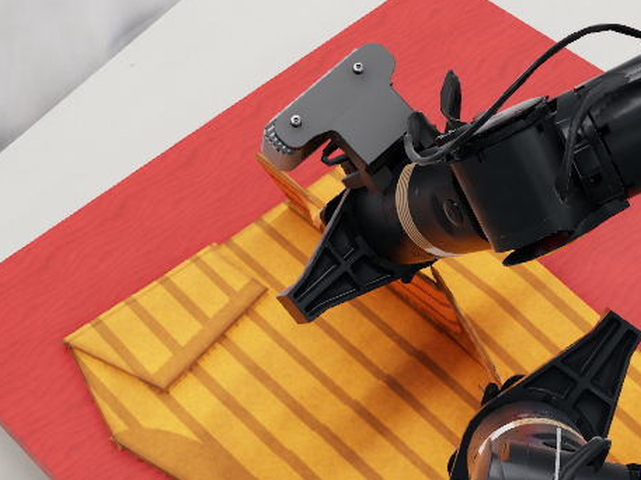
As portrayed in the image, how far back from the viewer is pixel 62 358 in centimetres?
95.9

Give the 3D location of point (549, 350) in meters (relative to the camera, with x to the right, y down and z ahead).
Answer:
(0.139, 0.067, 0.912)

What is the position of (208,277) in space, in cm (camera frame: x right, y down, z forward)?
(-7.3, 2.4, 97.9)

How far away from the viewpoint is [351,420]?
2.952 ft

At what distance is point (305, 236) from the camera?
39.29 inches

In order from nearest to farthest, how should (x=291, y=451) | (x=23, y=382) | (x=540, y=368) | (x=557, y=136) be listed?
(x=557, y=136)
(x=540, y=368)
(x=291, y=451)
(x=23, y=382)

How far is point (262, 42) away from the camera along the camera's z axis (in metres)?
1.282

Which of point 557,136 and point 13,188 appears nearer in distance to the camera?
point 557,136

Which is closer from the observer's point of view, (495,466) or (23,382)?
(495,466)

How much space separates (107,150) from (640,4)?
46.2cm

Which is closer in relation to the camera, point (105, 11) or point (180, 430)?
point (180, 430)

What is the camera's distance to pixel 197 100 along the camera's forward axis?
1.245 meters

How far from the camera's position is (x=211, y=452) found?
2.938 feet

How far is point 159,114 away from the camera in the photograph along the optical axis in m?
1.239

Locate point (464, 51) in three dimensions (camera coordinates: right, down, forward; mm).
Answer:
(106, -139, 1104)

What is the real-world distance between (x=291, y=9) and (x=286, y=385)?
0.482 metres

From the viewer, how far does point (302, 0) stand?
1.313 m

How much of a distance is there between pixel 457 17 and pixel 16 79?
0.358 meters

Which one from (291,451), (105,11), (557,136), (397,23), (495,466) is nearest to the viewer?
(495,466)

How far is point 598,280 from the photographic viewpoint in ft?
3.130

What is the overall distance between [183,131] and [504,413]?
590 mm

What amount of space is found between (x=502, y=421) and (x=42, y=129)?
66.9 cm

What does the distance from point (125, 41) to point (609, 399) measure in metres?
0.716
